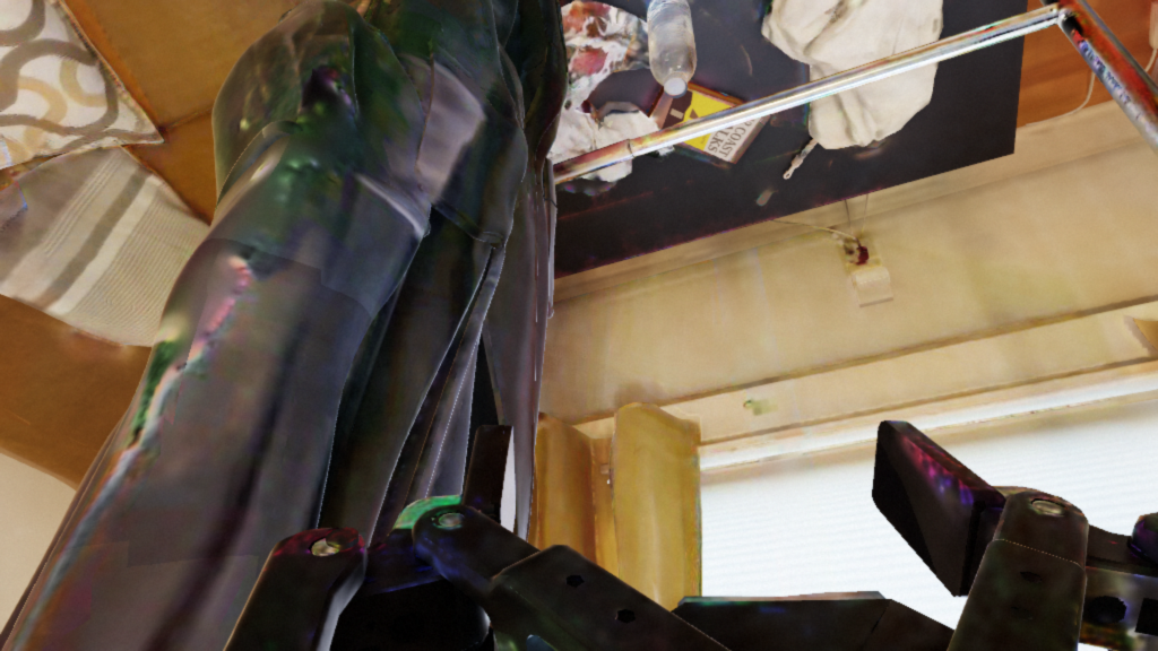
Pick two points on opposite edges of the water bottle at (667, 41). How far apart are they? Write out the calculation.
Real span ≈ 6.3 cm
Endpoints: (648, 43), (694, 40)
Span in the image = √((694 − 648)² + (43 − 40)²) = 46 px
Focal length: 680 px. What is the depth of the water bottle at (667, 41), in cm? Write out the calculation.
Depth = focal length × real span / span in the image = 680 × 6.3 / 46 = 93.1 cm
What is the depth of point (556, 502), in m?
1.287
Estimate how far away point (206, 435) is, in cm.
30.2
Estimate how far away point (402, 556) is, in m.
0.110
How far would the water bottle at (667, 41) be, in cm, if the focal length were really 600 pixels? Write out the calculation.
Depth = focal length × real span / span in the image = 600 × 6.3 / 46 = 82.2 cm
